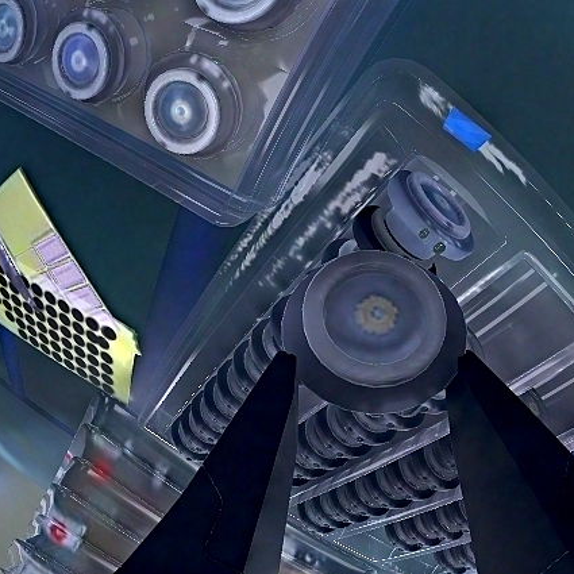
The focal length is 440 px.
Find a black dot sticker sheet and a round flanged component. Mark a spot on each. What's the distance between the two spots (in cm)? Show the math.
Black dot sticker sheet: at (85, 338), depth ≈ 29.9 cm
Round flanged component: at (389, 349), depth ≈ 8.8 cm
Gap in the image plane ≈ 18.8 cm
Depth gap = 29.9 − 8.8 = 21.1 cm
Straight-line distance = √(gap in the image plane² + depth gap²) = √(18.8² + 21.1²) = 28.3 cm
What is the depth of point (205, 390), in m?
0.247
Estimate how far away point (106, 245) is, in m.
0.237
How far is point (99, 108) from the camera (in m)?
0.157
